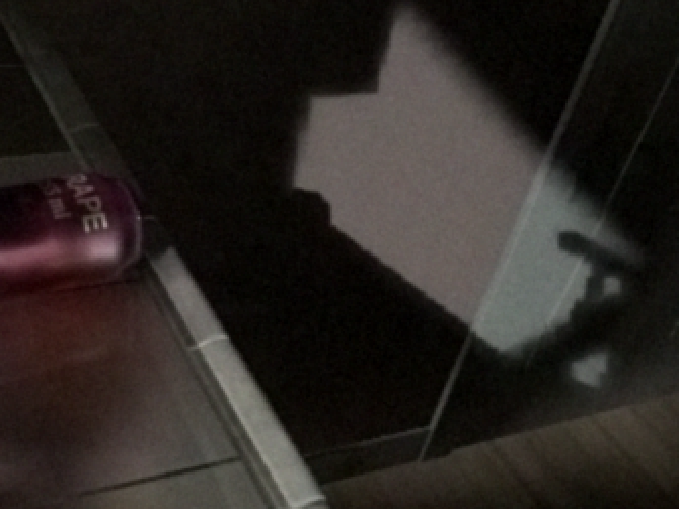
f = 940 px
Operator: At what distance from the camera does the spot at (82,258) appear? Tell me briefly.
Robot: 529 mm.
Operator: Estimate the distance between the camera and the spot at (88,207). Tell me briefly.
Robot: Somewhere near 531 mm.
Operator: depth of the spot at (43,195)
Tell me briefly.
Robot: Roughly 522 mm from the viewpoint.
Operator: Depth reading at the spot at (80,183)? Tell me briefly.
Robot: Close to 540 mm.
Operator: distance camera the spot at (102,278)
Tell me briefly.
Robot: The camera is 556 mm from the spot at (102,278).
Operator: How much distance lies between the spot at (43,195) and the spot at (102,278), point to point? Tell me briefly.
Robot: roughly 64 mm
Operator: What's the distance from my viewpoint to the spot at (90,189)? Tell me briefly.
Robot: Looks like 538 mm.
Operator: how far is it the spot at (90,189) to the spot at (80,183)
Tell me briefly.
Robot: They're about 8 mm apart.
